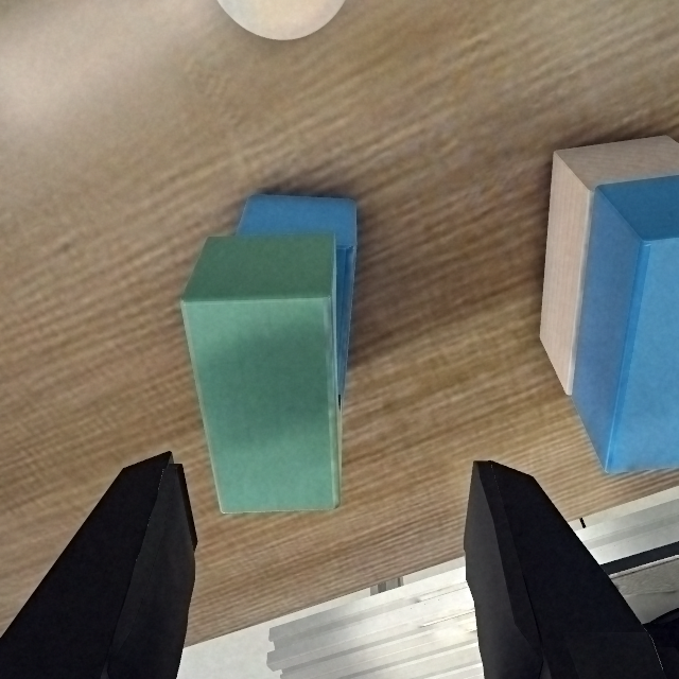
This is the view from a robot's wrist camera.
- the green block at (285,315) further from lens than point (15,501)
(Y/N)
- N
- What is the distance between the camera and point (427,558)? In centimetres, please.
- 26.5 cm
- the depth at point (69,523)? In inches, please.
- 9.9 in
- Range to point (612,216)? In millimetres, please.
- 135 mm
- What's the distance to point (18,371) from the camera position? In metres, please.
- 0.211 m
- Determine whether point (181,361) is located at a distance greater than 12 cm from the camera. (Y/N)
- Y
